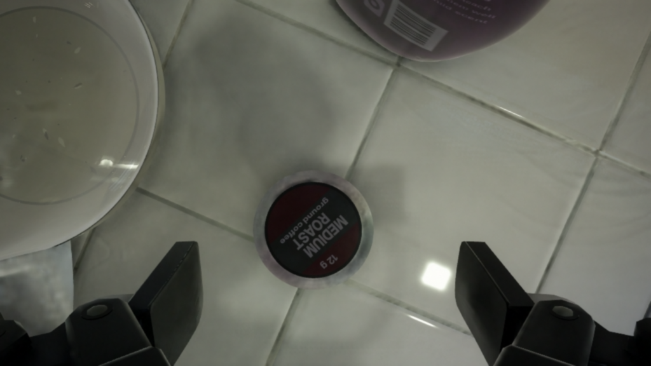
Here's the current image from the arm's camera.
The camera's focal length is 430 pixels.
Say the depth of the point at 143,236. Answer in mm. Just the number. 224
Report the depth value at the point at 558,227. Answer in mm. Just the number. 222
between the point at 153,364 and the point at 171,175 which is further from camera point at 171,175
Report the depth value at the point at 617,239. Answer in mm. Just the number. 222
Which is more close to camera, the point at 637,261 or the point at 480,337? point at 480,337
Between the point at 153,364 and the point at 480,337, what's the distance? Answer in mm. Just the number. 81
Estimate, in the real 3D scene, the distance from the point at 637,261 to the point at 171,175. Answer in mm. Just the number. 244
